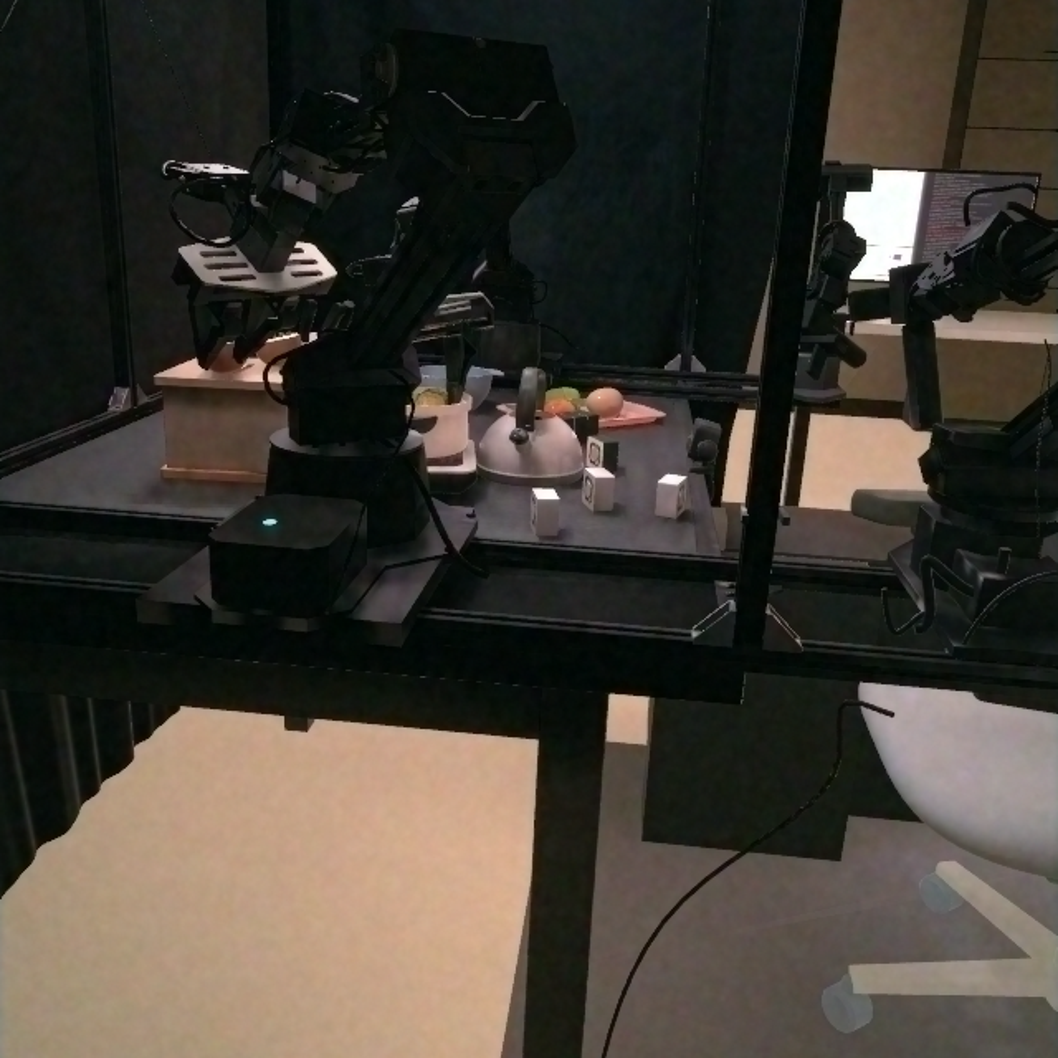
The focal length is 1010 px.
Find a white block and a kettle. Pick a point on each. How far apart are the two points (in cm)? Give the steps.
White block: pixel (673, 485), depth ≈ 100.4 cm
Kettle: pixel (509, 460), depth ≈ 110.1 cm
Offset in the image plane ≈ 16.8 cm
Depth offset = 110.1 - 100.4 = 9.7 cm
Distance = sqrt(offset in the image plane^2 + depth offset^2) = sqrt(16.8^2 + 9.7^2) = 19.4 cm
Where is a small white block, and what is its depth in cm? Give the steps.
Position in the image: (539, 513)
Opposite edges: (545, 489), (545, 535)
Size in pixels = 535 - 489 = 46 px
Real size ≈ 4.4 cm
Depth = focal length * real size / size in pixels = 1010 * 4.4 / 46 = 96.6 cm
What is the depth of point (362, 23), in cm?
171.4
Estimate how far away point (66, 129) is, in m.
1.168
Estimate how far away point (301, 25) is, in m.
1.734
